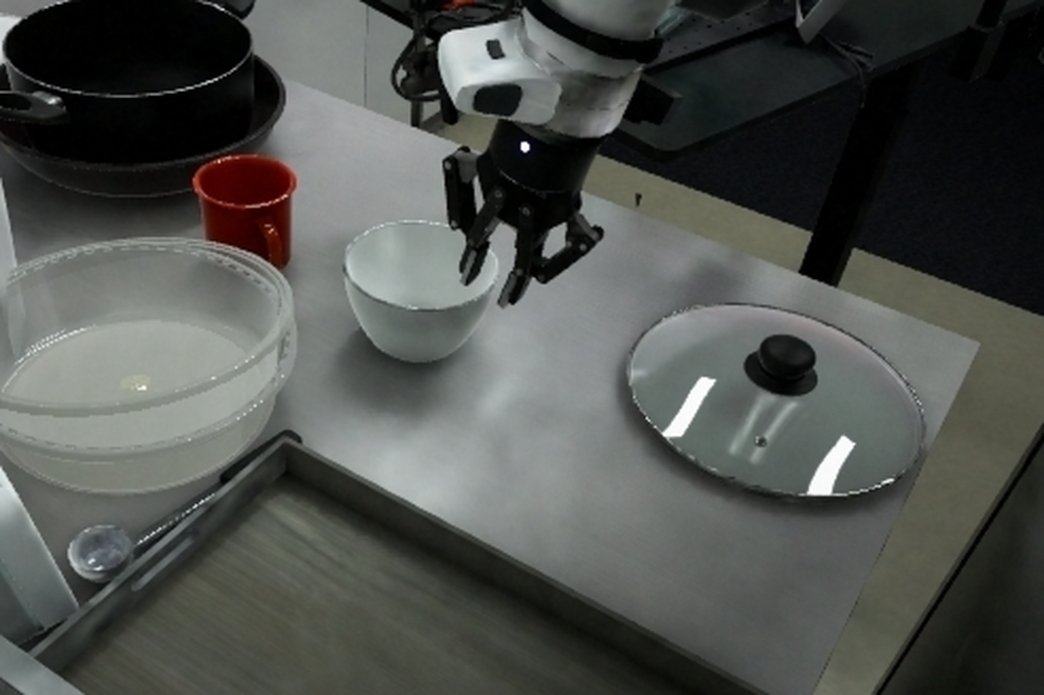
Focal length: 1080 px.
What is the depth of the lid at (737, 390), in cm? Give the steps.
Real span ≈ 24.5 cm
Edges: (629, 354), (921, 452)
Apparent span = √((921 - 629)² + (452 - 354)²) = 308 px
Depth = focal length · real span / apparent span = 1080 · 24.5 / 308 = 85.9 cm
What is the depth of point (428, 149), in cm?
119.2
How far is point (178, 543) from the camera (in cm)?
76.3
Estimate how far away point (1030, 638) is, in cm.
52.1
